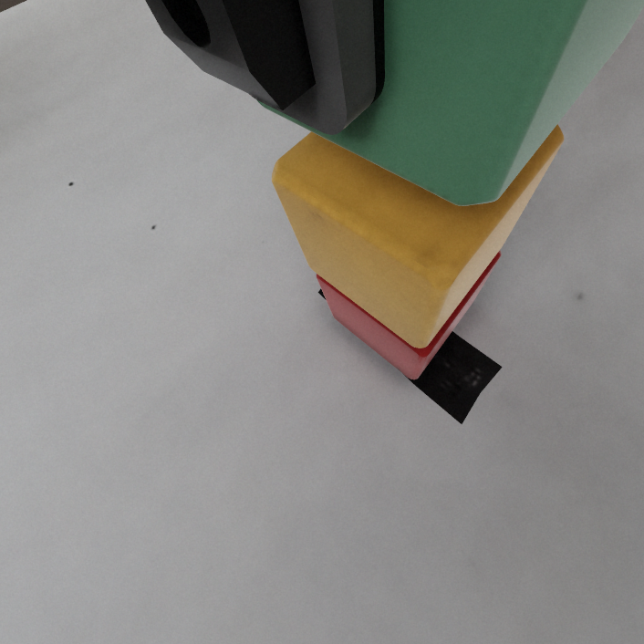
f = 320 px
**How far is point x=190, y=67 from where the picture was taken? Roughly is fine. Say it as you would aloud.**
twenty-five centimetres

**Guess how far point x=128, y=610 is from the lens. Roughly is fine. Say it as you would aloud.**
fourteen centimetres

**Point x=132, y=315 — depth? Roughly is fine. Say it as you would aloud.**
eighteen centimetres

